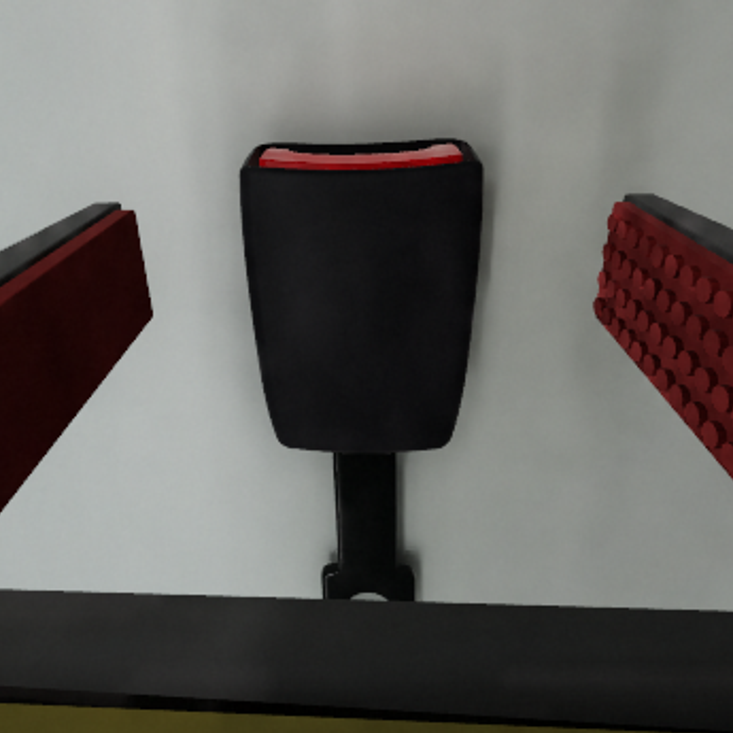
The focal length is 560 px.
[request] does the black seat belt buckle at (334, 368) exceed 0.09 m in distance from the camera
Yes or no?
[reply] Yes.
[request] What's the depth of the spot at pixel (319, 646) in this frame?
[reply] 2.7 cm.
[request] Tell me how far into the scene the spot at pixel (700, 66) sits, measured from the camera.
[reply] 12.3 cm.
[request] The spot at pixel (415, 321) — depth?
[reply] 11.8 cm.
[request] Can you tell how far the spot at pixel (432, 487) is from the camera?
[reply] 17.7 cm.
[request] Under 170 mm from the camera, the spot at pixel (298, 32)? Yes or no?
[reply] Yes.
